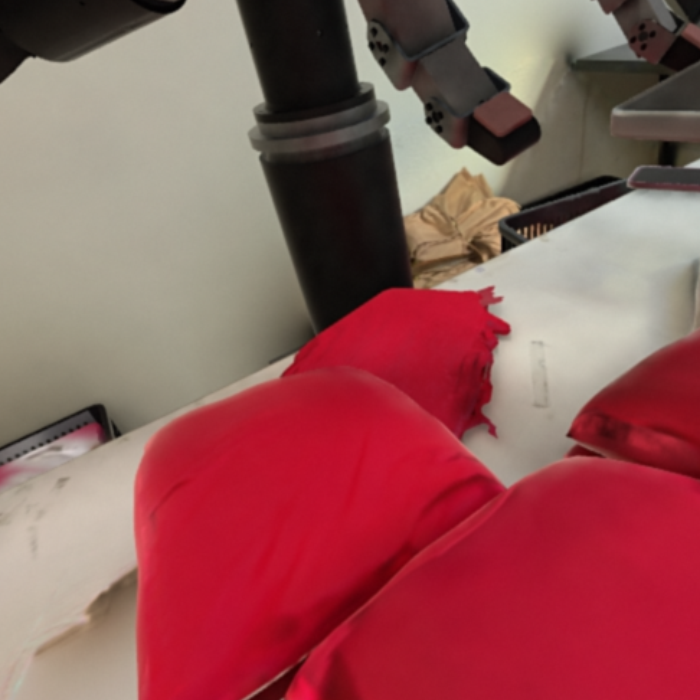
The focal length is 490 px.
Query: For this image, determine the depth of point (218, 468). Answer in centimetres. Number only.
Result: 27.6
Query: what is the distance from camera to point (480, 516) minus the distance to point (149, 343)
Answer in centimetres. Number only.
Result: -125.1
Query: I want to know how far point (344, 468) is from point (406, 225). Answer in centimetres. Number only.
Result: 146.8
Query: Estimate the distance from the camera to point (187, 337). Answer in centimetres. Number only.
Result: 151.8
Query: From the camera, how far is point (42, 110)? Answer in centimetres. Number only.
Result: 112.5
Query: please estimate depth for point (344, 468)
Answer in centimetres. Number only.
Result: 26.4
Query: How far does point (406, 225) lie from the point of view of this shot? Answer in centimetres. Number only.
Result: 163.4
